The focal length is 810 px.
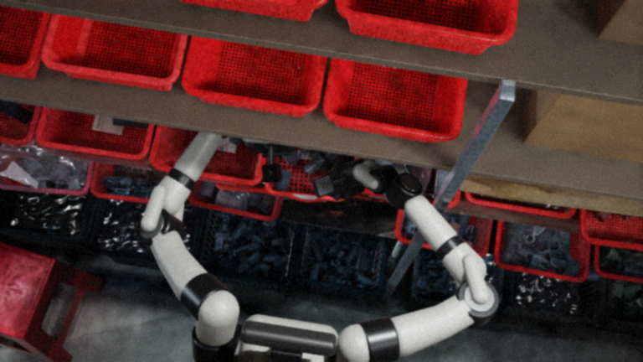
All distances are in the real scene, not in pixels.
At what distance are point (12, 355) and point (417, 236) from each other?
1627mm

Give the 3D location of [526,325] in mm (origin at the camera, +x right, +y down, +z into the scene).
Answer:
(766, 541, 3031)

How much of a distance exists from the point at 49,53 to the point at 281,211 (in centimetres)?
103.2

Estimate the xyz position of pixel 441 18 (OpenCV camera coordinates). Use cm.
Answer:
(20.4, -27.4, 137.1)

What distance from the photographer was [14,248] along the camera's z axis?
2.587 metres

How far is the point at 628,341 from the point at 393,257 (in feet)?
3.242

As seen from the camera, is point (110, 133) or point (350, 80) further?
point (110, 133)

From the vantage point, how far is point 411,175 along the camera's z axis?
1.757 meters

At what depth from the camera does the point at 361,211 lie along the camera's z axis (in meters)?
2.528

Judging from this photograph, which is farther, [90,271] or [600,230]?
[90,271]

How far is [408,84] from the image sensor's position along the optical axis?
1.775 metres

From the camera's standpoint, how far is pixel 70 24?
1722mm

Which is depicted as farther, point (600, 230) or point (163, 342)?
point (163, 342)

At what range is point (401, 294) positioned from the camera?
3048 mm

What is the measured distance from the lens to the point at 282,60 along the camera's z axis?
5.841ft

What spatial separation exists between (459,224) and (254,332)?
1.105 m

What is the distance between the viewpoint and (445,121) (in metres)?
1.697
